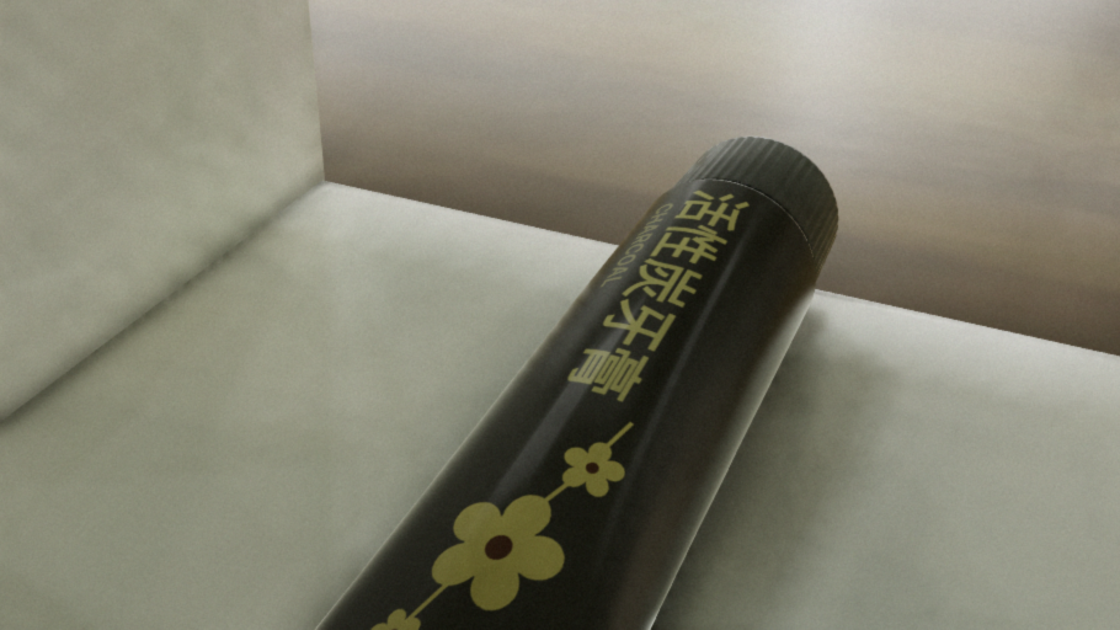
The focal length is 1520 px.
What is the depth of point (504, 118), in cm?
35.3
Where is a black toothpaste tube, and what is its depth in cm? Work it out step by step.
Position in the image: (677, 295)
Endpoints: (507, 385), (695, 533)
Span in pixels = √((695 − 507)² + (533 − 385)²) = 239 px
Real span ≈ 3.2 cm
Distance from the camera = focal length × real span ÷ span in pixels = 1520 × 3.2 ÷ 239 = 20.4 cm
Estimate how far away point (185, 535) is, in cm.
20.5
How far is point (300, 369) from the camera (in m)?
0.240
